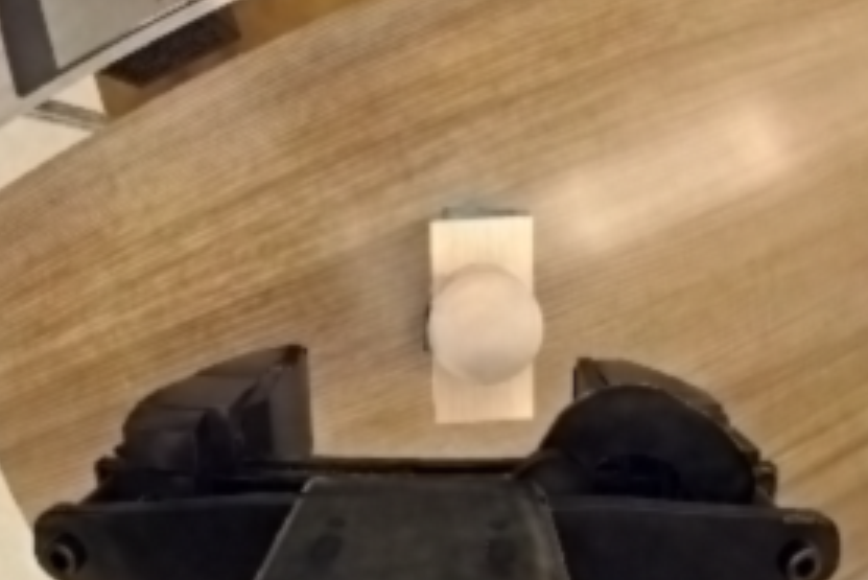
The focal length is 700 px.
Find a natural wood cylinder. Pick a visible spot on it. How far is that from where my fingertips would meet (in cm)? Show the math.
Where the fingertips would meet: at (439, 409), depth ≈ 13.9 cm
Natural wood cylinder: at (484, 343), depth ≈ 17.2 cm
Ahead = object depth - fingertip depth = 17.2 - 13.9 = 3.3 cm
Right of the fingertips ≈ 1.0 cm
Down from the fingertips ≈ -1.0 cm
Straight-line distance = √(ahead² + right² + down²) = √(3.3² + 1.0² + (-1.0)²) = 3.6 cm
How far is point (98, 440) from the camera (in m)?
0.327
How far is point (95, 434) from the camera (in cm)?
32.6
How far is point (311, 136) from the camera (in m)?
0.317
